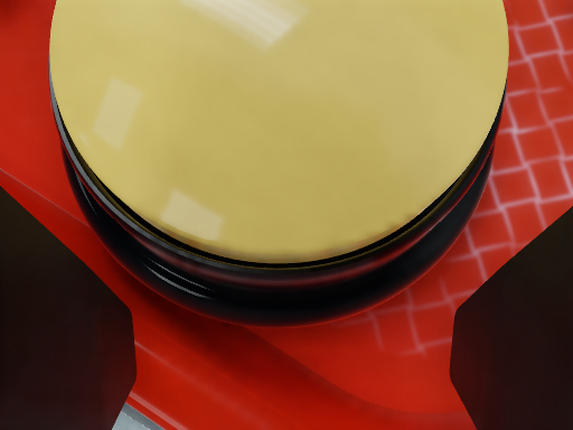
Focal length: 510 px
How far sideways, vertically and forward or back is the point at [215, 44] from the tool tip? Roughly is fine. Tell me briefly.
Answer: That's 1 cm left, 4 cm up and 1 cm forward.
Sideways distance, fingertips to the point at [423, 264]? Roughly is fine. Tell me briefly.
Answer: It comes to 2 cm right.
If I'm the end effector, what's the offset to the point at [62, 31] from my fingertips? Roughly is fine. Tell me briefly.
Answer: Estimate: 3 cm left, 5 cm up and 1 cm forward.
